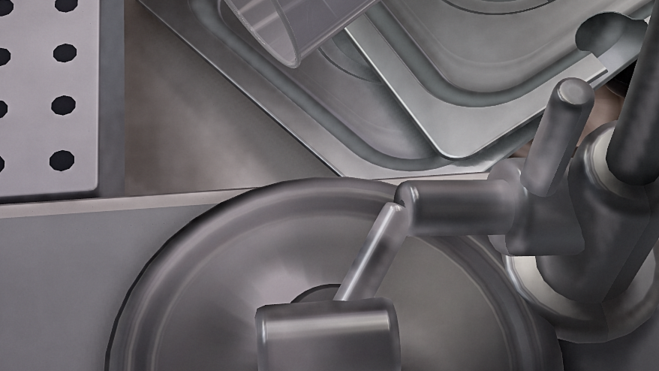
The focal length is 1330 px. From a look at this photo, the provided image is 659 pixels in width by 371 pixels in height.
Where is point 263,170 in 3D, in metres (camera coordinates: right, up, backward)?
(-0.026, 0.006, -0.516)

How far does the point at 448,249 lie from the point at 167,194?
6.0 cm

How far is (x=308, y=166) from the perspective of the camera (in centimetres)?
51.7

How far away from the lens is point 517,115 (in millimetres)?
480

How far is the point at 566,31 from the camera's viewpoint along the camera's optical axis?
50.4cm

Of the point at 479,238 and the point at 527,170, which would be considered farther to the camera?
the point at 479,238

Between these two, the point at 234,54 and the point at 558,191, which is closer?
the point at 558,191

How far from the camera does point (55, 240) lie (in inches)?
10.76

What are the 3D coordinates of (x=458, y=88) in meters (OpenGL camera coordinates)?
(0.049, 0.037, -0.504)

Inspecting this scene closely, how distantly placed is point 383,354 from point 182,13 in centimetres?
33.6

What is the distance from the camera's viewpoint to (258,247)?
0.267 meters

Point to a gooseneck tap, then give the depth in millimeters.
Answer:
(615,194), 226 millimeters

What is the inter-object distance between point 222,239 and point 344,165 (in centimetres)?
21.7

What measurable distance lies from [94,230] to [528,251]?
0.301ft

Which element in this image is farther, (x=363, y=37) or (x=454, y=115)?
(x=363, y=37)

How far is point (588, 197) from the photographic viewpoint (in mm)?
229

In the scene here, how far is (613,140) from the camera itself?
8.81 inches

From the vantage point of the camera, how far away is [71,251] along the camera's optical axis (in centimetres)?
27.2
